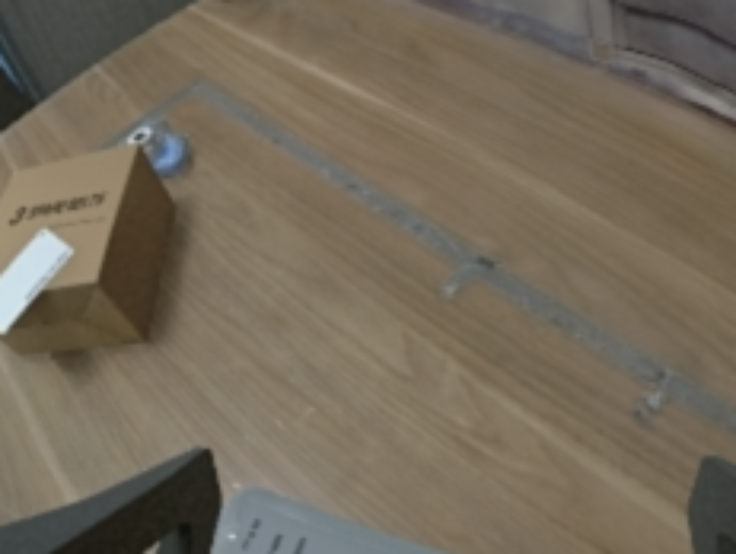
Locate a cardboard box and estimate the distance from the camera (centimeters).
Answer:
(116, 234), 47.0 centimeters

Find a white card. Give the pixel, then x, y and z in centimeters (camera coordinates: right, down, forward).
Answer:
(33,275), at (-26.5, 0.2, 45.1)

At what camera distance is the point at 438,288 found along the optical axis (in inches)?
18.70

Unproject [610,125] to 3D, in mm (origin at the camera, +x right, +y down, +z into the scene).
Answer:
(224, -140, 541)

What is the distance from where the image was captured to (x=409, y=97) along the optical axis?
2.040 feet

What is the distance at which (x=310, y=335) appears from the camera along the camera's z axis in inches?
18.65

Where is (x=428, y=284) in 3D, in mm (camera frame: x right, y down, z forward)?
(46, 6, 479)

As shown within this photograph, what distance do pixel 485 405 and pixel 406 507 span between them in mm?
87

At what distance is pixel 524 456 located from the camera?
1.255 ft

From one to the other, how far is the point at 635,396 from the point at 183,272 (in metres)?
0.38

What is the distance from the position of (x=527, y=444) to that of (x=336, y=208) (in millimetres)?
266

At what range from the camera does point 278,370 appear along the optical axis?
1.513 feet

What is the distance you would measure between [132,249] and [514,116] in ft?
1.21

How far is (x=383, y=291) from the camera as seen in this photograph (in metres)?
0.48

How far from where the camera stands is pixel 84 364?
503 millimetres

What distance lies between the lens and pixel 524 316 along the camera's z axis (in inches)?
17.46
